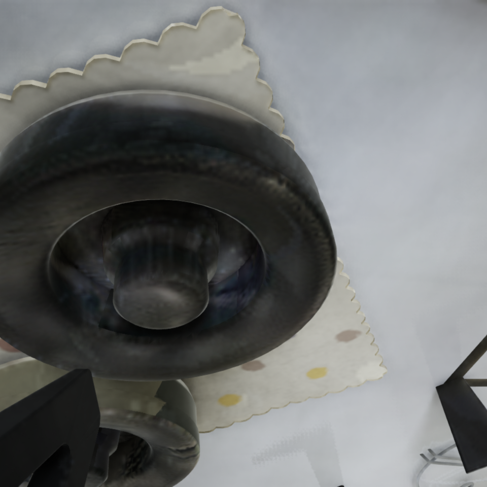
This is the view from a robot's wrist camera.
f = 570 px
Q: The surface at (33,151): lateral and vertical shift needed to align the TCP?
A: Left 7.8 cm; up 3.1 cm
Q: How much farther forward along the approach axis is the burner cap ring at (124,289) than the fingertips?
A: ~6.9 cm
Q: Determine whether the gripper is lined up with the burner cap ring at (124,289) to a tolerance of 3 cm. Reply YES or NO.
A: NO
Q: Sideways, where's the surface at (79,147) compared to the fingertips?
A: Left 6.3 cm
Q: The surface at (33,151): how far in front of the fingers, along the direction the hand points?
A: ~6.3 cm
